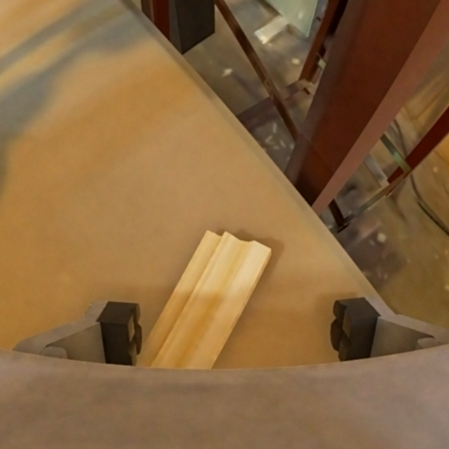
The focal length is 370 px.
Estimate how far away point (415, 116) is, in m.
1.030
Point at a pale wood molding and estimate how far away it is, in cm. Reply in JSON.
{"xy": [199, 342], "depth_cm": 11.0}
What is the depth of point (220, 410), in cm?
5.1
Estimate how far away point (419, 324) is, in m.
0.087
